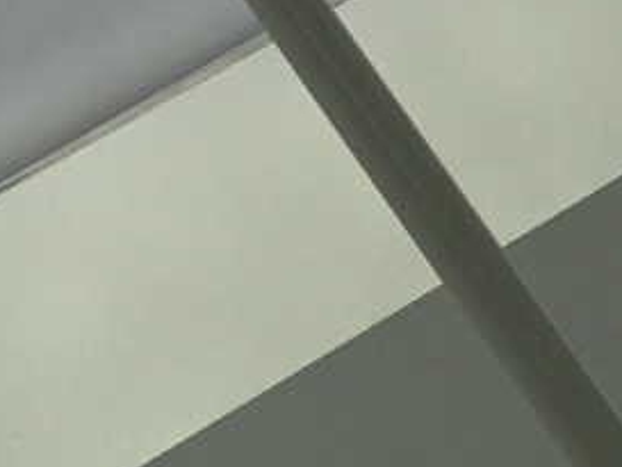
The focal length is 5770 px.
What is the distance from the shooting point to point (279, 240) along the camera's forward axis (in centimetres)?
460.8

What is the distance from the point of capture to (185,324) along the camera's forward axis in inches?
180.40

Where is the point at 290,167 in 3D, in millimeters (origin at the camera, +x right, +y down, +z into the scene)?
(-16, -53, 4635)

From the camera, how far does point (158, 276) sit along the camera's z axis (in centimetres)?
460.2

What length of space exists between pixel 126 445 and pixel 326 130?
0.31 m

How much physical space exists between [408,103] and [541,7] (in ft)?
0.45

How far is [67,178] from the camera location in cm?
464.4

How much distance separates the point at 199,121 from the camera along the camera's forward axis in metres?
4.66

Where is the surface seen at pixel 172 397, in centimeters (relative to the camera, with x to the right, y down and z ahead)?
(-11.0, 12.9, 455.6)

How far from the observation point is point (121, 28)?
180.45 inches

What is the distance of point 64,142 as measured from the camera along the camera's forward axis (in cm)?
469.3

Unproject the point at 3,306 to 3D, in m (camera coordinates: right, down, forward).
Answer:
(-0.245, 0.058, 4.600)

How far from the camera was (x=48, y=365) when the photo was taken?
15.011ft

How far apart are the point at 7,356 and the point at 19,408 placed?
47 millimetres

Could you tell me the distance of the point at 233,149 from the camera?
4.64 meters
